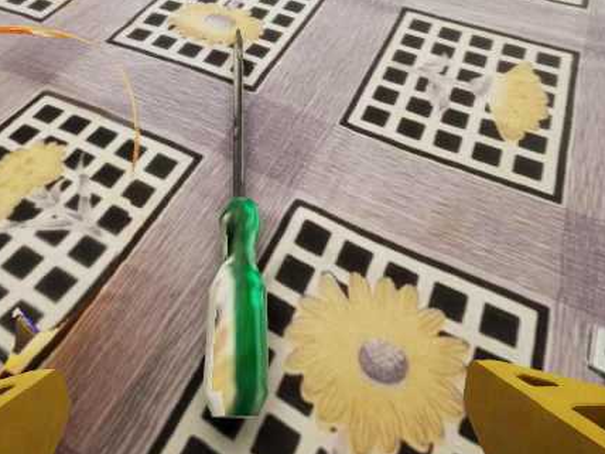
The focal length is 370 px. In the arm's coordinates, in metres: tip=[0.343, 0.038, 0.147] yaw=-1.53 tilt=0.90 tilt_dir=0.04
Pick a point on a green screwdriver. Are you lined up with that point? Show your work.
Green screwdriver: pixel (243, 337)
Going straight down, the gripper lands at: (265, 400)
Error right in the picture ≈ -0.007 m
Error up in the picture ≈ 0.018 m
Picture right, in the arm's axes = (cos(yaw), sin(yaw)) = (cos(-1.53), sin(-1.53)) = (0.041, -0.999)
Picture up, in the arm's axes = (-sin(yaw), cos(yaw)) = (0.999, 0.041)
Move = error right × picture right + error up × picture up = -0.007 × (0.041, -0.999) + 0.018 × (0.999, 0.041) = (0.018, 0.008) m
Goal = tip + move = (0.343, 0.038) + (0.018, 0.008) = (0.361, 0.046) m
Length of the move = √(0.018² + 0.008²) = 0.01970 m
Lined up (within 0.02 m)? 0.01970 < 0.02, so yes
